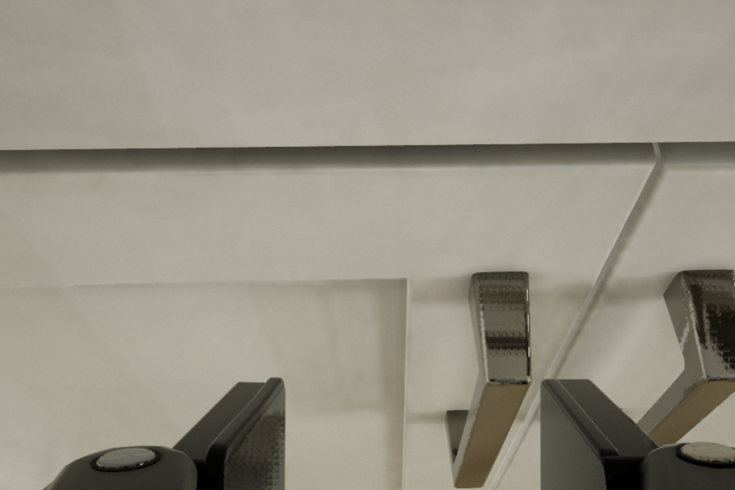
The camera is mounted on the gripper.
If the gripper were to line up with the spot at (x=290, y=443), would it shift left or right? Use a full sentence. In this image, the spot at (x=290, y=443) sits on the gripper's left.
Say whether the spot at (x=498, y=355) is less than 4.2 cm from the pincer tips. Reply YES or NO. NO
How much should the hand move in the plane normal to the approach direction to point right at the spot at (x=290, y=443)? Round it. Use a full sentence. The sideways and vertical offset from the gripper's axis to the spot at (x=290, y=443) is 6 cm to the left and 9 cm down.
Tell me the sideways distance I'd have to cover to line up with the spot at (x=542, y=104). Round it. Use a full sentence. The off-center distance of the spot at (x=542, y=104) from the gripper centerline is 3 cm to the right.
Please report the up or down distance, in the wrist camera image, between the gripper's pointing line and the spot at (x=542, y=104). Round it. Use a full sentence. In the gripper frame, the vertical correction needed to align with the spot at (x=542, y=104) is 6 cm up.
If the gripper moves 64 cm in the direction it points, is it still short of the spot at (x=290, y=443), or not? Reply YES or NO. NO
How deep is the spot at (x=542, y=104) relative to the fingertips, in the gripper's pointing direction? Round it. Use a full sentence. Along the gripper's pointing direction, the spot at (x=542, y=104) lies ahead of the fingertips by 3 cm.
